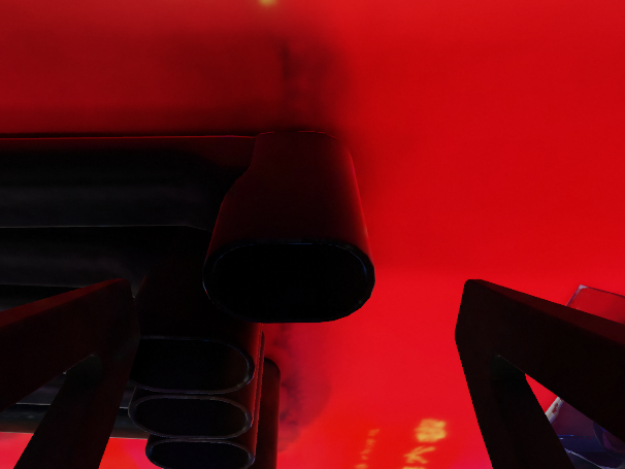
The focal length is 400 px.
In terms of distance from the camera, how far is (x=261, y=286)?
0.296 ft

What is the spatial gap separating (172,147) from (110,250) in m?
0.036

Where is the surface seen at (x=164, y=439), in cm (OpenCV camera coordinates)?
(-4.3, 5.9, 11.5)

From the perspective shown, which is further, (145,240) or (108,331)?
(145,240)

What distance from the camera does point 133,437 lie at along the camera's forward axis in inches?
6.99

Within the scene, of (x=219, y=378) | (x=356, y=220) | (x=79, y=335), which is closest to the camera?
(x=79, y=335)

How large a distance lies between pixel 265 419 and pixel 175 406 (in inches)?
1.61

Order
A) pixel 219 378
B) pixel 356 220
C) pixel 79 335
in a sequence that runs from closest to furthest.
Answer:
pixel 79 335 < pixel 356 220 < pixel 219 378

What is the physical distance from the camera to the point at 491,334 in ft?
0.215

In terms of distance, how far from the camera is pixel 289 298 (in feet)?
0.288

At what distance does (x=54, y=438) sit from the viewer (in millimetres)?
59

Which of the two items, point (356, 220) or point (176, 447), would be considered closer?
point (356, 220)

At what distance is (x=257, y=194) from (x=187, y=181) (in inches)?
0.97

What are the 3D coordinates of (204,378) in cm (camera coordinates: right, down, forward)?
(-2.8, 3.7, 10.2)

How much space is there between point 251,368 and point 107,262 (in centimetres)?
5.3

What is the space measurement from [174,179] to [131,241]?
2.6cm

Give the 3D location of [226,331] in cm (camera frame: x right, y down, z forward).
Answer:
(-1.9, 2.2, 8.9)

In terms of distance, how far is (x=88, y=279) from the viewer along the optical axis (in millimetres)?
118

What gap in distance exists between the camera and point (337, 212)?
7.7cm

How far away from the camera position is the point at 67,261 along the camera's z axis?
4.45 inches

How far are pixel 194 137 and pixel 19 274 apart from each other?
0.222ft

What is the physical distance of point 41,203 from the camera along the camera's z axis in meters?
0.101

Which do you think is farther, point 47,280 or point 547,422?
point 47,280
